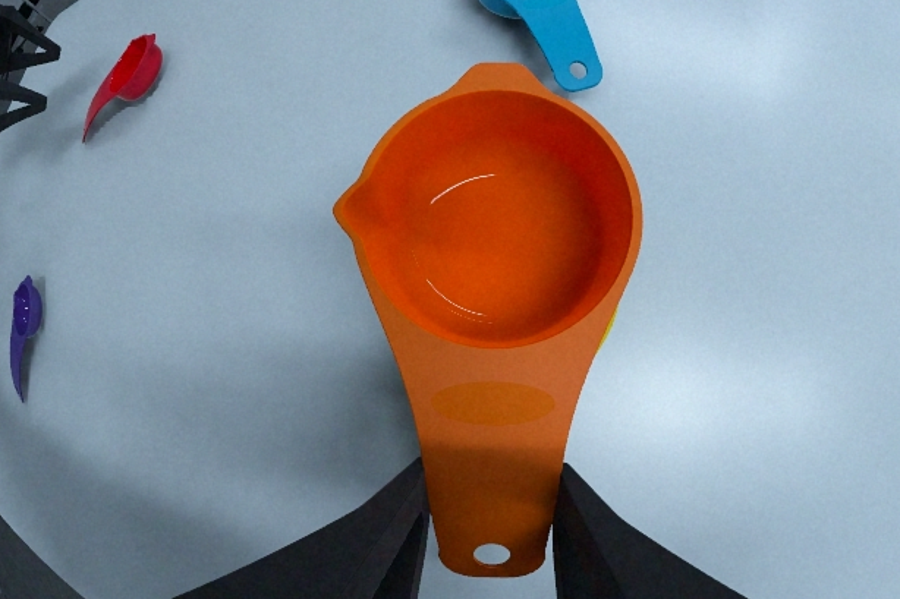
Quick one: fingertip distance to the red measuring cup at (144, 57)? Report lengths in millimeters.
387 millimeters
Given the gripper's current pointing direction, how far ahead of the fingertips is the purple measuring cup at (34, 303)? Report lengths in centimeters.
9.9 centimeters
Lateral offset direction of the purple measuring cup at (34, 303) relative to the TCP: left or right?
left
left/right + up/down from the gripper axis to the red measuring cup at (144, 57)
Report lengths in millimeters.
left: 290 millimeters, then up: 190 millimeters
